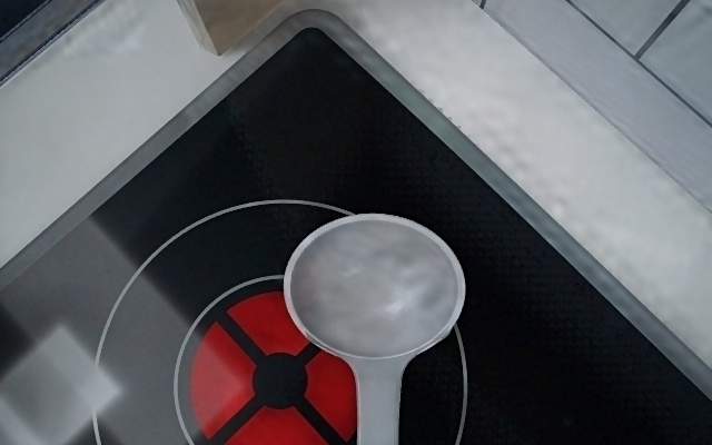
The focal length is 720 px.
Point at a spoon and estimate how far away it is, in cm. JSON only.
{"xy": [375, 286], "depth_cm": 16.5}
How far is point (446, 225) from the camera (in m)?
0.22
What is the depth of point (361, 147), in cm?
22.2
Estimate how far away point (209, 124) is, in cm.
22.5
